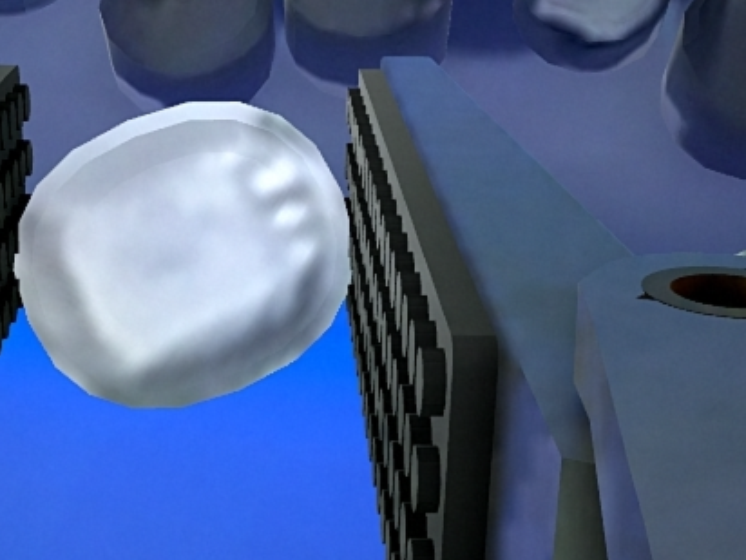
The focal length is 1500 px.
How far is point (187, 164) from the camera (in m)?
0.135
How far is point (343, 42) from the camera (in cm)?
23.4
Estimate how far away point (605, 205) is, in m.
0.240
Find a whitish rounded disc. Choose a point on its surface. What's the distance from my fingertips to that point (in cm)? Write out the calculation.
Where the fingertips would meet: pixel (189, 182), depth: about 13.3 cm
Whitish rounded disc: pixel (238, 280), depth: about 13.7 cm
Ahead = object depth - fingertip depth = 13.7 - 13.3 = 0.4 cm
Right of the fingertips: about 0.4 cm
Down from the fingertips: about 0.8 cm
Straight-line distance = sqrt(ahead^2 + right^2 + down^2) = sqrt(0.4^2 + 0.4^2 + 0.8^2) = 1.0 cm
